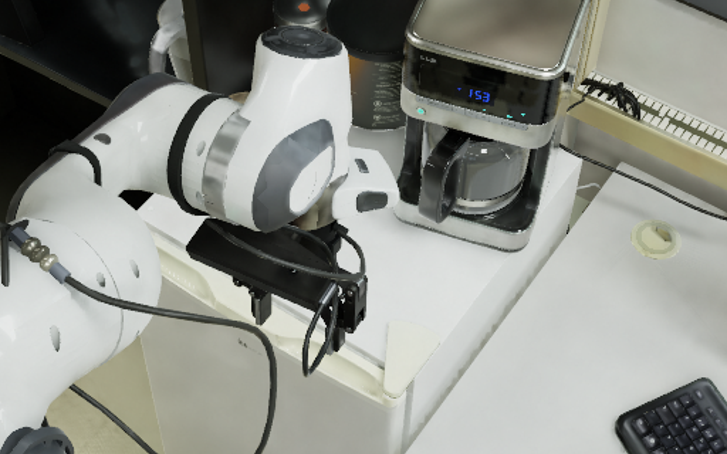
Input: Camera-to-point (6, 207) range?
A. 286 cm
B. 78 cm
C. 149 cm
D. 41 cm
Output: A.
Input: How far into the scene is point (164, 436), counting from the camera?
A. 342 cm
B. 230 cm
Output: B.
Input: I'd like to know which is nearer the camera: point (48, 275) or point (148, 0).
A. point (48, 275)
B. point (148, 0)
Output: A.
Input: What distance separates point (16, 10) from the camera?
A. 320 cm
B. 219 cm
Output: B.
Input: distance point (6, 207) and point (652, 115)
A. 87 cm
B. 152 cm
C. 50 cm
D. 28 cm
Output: B.
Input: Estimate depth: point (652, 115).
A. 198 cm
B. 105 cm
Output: A.
